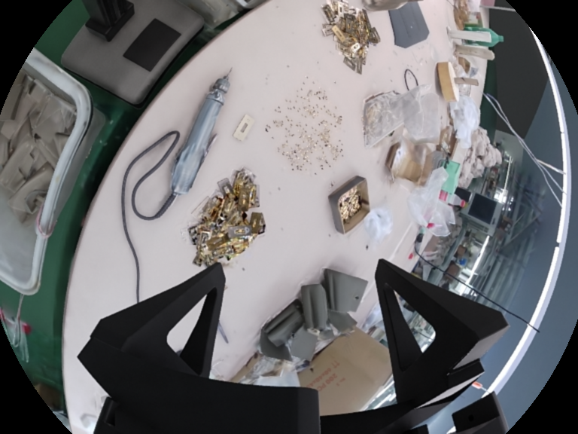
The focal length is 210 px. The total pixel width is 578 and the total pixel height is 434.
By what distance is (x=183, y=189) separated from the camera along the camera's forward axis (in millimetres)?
309

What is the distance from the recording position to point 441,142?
0.873m

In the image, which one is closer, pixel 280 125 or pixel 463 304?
pixel 463 304

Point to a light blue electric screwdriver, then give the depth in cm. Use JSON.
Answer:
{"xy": [214, 99], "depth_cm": 28.2}

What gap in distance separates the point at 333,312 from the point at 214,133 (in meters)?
0.610

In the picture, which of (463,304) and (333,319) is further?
(333,319)

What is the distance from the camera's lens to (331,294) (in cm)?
63.2

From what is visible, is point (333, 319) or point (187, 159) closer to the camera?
point (187, 159)

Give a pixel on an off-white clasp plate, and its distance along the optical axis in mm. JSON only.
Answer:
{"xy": [239, 134], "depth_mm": 354}

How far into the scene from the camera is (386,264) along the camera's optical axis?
0.099 metres

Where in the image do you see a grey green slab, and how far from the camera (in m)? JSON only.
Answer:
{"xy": [320, 320], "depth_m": 0.572}

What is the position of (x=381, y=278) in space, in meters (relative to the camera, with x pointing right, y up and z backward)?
(0.051, -0.034, -0.105)

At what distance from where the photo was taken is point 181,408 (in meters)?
0.029

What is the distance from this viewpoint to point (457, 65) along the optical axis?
2.316 ft

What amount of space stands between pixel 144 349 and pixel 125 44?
97.6 centimetres

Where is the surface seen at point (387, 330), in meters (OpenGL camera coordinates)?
(0.051, -0.059, -0.091)

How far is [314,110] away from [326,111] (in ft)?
0.118

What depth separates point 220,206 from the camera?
0.389 metres

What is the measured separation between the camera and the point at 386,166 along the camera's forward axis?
0.658 meters

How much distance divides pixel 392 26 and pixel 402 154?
0.468 meters
